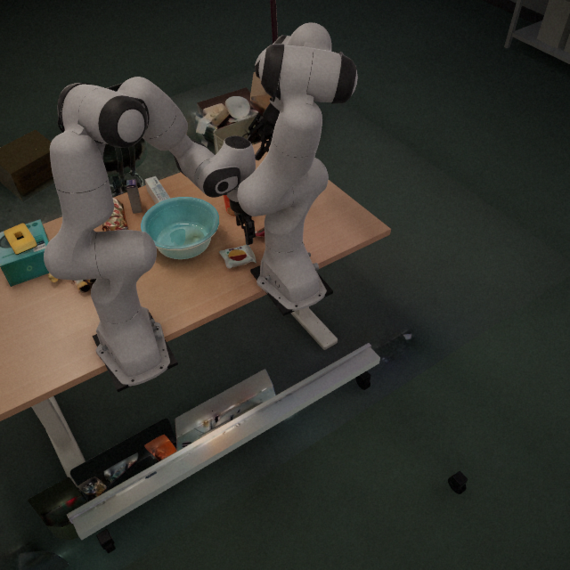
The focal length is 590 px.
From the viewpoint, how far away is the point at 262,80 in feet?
4.23

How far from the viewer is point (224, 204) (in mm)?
1987

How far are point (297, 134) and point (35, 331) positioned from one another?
946 millimetres

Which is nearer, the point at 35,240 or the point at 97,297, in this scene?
the point at 97,297

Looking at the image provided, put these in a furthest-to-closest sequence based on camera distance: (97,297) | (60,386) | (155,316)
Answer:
(155,316) > (60,386) > (97,297)

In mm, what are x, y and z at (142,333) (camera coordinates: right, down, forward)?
(-373, 126, 1530)

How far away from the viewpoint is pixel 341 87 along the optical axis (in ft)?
4.19

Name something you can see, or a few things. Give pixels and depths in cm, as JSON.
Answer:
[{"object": "yellow sponge", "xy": [9, 234], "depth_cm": 176.9}, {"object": "white snack packet", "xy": [236, 260], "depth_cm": 181.4}, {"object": "light blue basin", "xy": [175, 216], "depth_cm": 194.2}]

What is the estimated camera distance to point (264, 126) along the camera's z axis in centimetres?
182.9

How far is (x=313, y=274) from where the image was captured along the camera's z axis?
170.2cm

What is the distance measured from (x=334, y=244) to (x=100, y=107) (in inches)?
36.36

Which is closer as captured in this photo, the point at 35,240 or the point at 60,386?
the point at 60,386

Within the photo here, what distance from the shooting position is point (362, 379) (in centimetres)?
227.4

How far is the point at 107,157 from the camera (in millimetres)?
2489

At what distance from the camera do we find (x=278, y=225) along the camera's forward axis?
1605 millimetres

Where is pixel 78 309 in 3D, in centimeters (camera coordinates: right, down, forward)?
(-60.4, 7.2, 172.0)

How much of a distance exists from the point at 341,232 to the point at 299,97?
70.5cm

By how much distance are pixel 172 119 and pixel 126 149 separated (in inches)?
50.75
